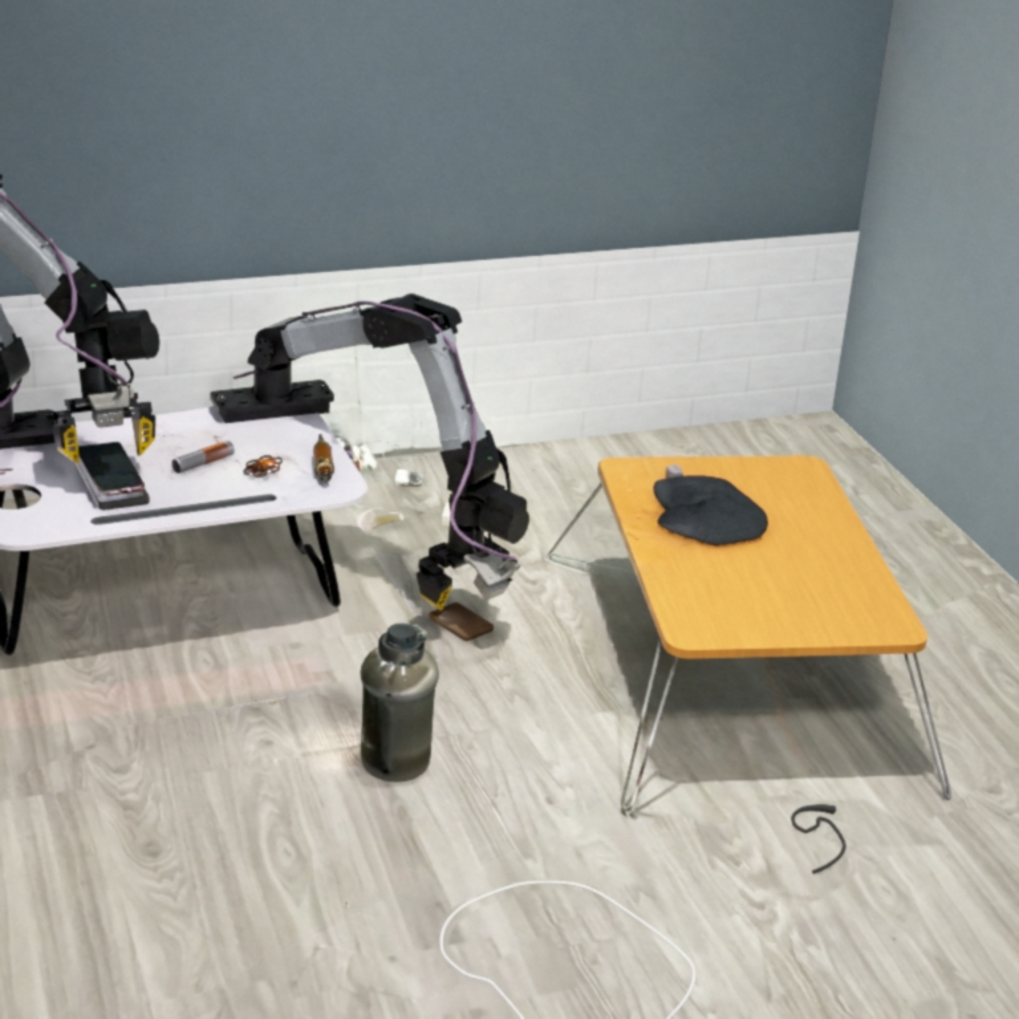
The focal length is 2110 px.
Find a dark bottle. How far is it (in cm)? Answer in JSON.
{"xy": [393, 726], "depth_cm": 299.8}
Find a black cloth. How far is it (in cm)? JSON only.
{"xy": [713, 508], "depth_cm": 330.0}
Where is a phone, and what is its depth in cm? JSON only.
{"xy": [109, 458], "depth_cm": 327.8}
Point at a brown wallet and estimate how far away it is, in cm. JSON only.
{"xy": [475, 624], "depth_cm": 342.7}
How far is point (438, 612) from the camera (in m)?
3.452
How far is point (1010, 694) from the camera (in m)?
3.370
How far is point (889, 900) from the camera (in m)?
2.894
